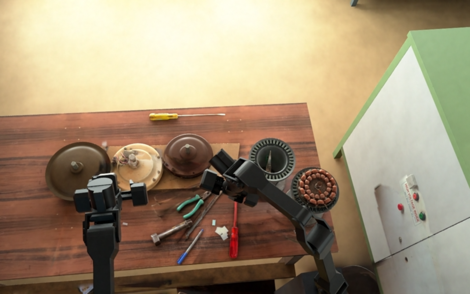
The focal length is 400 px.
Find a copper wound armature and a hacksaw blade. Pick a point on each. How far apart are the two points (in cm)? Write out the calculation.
Copper wound armature: pixel (308, 190), depth: about 124.4 cm
Hacksaw blade: pixel (214, 199), depth: about 142.3 cm
Difference across the image: about 30.9 cm
Depth difference = 142.3 - 124.4 = 17.9 cm
Distance = sqrt(difference across the image^2 + depth difference^2) = sqrt(30.9^2 + 17.9^2) = 35.7 cm
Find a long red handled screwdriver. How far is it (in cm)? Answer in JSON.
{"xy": [233, 254], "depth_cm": 132.1}
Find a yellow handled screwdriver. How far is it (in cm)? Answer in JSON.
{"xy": [161, 117], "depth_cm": 153.4}
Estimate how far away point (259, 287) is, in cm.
187.6
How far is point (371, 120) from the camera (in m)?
1.837
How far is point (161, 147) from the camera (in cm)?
148.7
